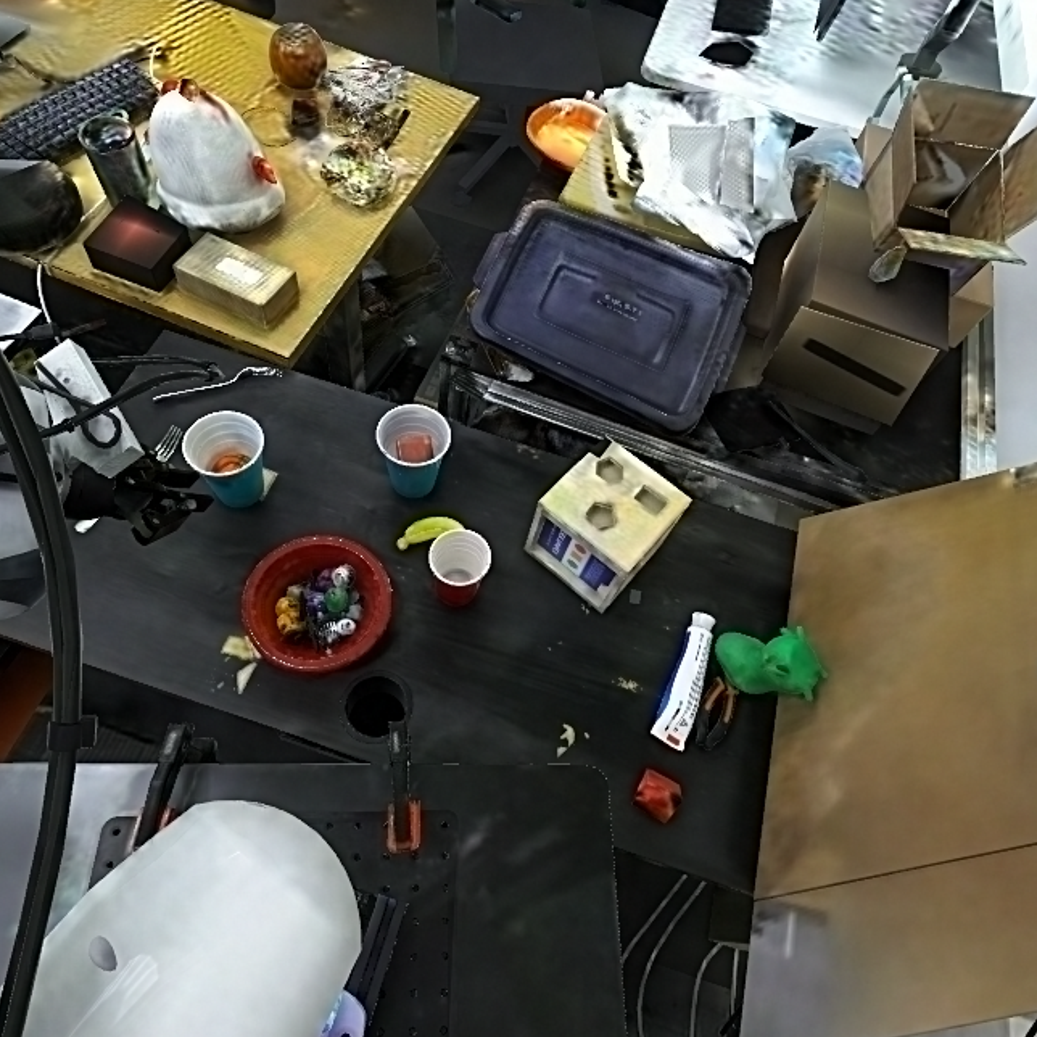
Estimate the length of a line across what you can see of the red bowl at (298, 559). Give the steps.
Real span ≈ 17.9 cm
Edge pixels: (241, 604), (392, 604)
Apparent span = 392 - 241 = 151 px
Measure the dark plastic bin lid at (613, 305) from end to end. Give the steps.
Real span ≈ 39.6 cm
Edge pixels: (489, 244), (732, 365)
Apparent span = √((732 - 489)² + (365 - 244)²) = 271 px
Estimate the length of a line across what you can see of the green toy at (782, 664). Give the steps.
Real span ≈ 11.3 cm
Edge pixels: (723, 670), (817, 662)
Apparent span = √((817 - 723)² + (670 - 662)²) = 94 px
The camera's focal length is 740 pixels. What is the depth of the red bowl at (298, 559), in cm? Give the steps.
Depth = focal length × real span / apparent span = 740 × 17.9 / 151 = 87.7 cm
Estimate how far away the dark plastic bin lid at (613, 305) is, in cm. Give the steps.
Depth = focal length × real span / apparent span = 740 × 39.6 / 271 = 108.1 cm
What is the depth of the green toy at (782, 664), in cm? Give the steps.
Depth = focal length × real span / apparent span = 740 × 11.3 / 94 = 89.0 cm
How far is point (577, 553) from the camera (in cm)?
95.3
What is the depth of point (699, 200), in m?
1.073
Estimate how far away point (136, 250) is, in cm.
110.7
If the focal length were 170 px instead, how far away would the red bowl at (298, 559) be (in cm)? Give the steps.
Depth = focal length × real span / apparent span = 170 × 17.9 / 151 = 20.2 cm
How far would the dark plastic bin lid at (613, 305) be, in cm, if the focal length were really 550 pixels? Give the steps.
Depth = focal length × real span / apparent span = 550 × 39.6 / 271 = 80.4 cm
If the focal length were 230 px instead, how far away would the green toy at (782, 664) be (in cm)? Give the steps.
Depth = focal length × real span / apparent span = 230 × 11.3 / 94 = 27.6 cm
